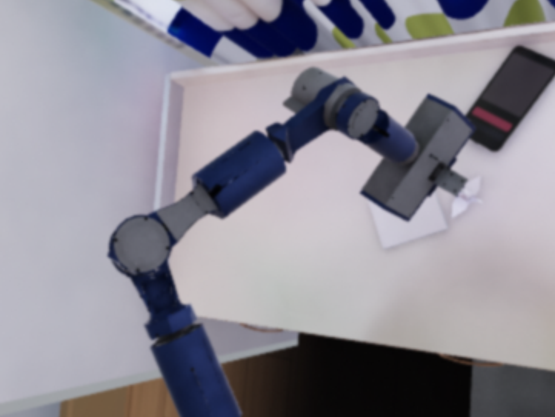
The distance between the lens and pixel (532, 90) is 90.7 cm.
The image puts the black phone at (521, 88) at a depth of 91.4 cm.
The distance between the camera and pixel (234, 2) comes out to 103.8 cm.
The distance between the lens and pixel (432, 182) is 80.5 cm.
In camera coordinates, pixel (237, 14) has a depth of 107.4 cm.
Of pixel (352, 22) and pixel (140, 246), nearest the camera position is pixel (140, 246).
